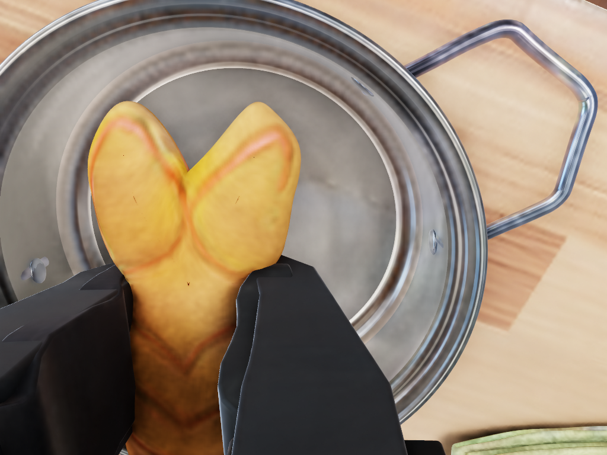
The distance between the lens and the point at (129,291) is 6.5 cm.
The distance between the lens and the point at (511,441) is 12.5 cm.
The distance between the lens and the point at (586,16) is 9.2 cm.
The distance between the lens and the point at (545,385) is 12.5 cm.
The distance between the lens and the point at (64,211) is 10.3 cm.
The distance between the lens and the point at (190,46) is 8.9 cm.
